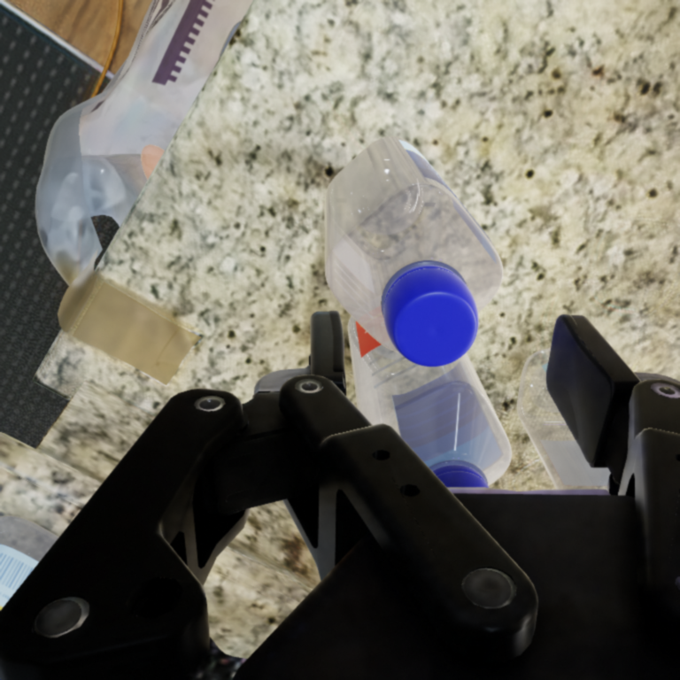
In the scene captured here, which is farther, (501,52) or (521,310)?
(521,310)

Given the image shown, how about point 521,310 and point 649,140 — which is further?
point 521,310

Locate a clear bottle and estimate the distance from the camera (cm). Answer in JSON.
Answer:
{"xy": [409, 204], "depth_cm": 23.1}

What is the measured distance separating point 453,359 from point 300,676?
147mm

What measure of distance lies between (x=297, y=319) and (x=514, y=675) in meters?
0.34

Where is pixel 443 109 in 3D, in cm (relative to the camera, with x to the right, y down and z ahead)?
(5.7, -12.7, 34.4)

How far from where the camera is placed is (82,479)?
0.32 m

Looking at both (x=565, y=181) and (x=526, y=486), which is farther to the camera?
(x=526, y=486)

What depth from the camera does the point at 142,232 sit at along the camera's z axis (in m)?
0.37

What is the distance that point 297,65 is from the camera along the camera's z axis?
333 mm

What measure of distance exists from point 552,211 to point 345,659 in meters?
0.34

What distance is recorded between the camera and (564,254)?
0.38 m

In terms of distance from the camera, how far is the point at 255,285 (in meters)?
0.39

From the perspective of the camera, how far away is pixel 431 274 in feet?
0.67

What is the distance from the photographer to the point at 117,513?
0.09 meters

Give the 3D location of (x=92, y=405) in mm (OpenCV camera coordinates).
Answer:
(-157, 41, 397)

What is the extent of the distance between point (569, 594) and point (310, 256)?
0.32 metres

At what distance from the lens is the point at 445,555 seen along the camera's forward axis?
76mm
